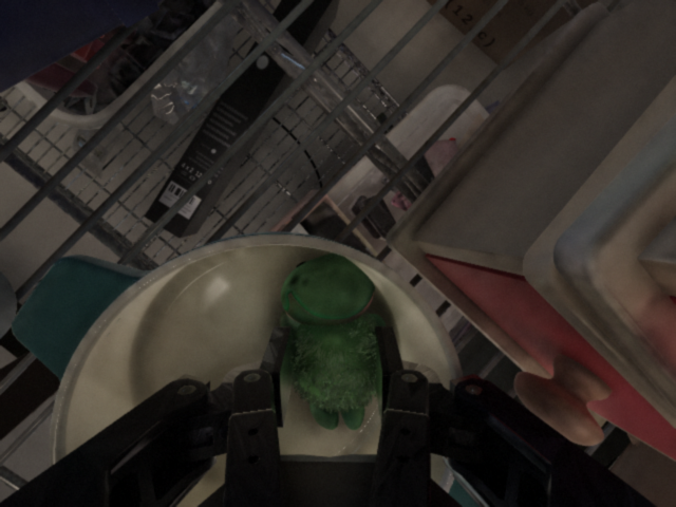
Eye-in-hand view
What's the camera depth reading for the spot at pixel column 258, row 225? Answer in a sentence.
The camera is separated from the spot at pixel column 258, row 225 by 87.4 centimetres.

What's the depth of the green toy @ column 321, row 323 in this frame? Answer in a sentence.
The depth of the green toy @ column 321, row 323 is 15.8 centimetres.

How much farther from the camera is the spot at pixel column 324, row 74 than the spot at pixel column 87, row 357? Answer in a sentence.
The additional distance from the camera to the spot at pixel column 324, row 74, beyond the spot at pixel column 87, row 357, is 6.4 centimetres.

